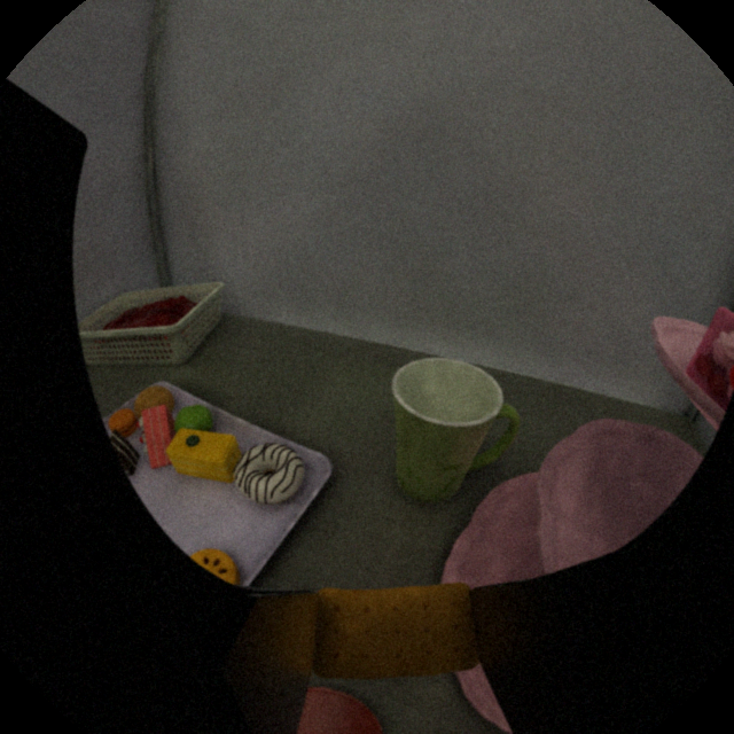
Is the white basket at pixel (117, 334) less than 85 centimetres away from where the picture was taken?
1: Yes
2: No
1
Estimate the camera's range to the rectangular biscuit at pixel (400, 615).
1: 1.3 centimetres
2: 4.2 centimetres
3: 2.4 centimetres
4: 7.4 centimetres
4
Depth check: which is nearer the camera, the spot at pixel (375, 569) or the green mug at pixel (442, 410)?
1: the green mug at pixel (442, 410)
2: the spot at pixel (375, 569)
2
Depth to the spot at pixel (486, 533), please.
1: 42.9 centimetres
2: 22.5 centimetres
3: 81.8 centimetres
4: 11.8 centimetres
2
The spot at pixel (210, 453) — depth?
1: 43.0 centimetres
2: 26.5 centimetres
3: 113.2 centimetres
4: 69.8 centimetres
2
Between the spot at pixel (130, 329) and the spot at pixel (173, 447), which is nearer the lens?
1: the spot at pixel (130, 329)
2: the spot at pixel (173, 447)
2
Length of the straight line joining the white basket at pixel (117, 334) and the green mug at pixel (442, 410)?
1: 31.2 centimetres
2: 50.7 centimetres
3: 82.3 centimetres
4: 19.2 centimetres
2
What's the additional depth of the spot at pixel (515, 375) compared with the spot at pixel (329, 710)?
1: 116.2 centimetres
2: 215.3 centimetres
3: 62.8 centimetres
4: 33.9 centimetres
4
